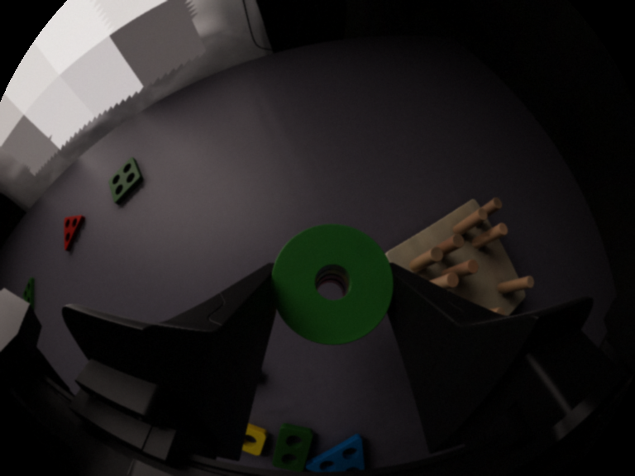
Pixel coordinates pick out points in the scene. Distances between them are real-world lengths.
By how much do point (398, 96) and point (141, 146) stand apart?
322 mm

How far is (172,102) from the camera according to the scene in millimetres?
248

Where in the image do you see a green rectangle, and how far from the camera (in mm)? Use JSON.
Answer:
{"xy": [305, 444], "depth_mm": 133}

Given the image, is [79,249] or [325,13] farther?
[325,13]

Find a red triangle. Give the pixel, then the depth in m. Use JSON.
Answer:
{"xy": [72, 231], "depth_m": 0.187}

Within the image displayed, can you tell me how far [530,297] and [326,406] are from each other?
0.221 metres

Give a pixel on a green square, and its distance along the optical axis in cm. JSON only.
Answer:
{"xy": [118, 198], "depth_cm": 19.6}

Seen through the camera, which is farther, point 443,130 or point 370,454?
point 443,130

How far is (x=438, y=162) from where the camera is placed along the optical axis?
21.0cm

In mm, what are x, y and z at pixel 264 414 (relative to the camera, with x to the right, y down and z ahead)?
(-41, 139, 148)

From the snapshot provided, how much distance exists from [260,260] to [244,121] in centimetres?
15.5

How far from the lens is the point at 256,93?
241mm

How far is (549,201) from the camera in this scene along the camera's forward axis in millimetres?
199

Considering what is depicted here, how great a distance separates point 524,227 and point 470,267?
0.144 meters

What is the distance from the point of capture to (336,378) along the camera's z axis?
0.157 m

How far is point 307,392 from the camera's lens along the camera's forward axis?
0.154 metres

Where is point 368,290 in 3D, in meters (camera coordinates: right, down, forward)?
(0.018, 0.019, 0.082)

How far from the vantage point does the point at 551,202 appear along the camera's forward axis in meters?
0.198

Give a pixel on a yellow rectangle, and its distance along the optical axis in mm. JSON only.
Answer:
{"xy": [255, 450], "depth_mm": 131}

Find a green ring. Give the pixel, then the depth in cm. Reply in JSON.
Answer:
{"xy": [360, 254], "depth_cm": 8.6}

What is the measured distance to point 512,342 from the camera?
3.0cm

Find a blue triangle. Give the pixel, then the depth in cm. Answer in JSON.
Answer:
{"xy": [357, 459], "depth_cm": 12.8}

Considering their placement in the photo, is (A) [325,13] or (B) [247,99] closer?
(B) [247,99]
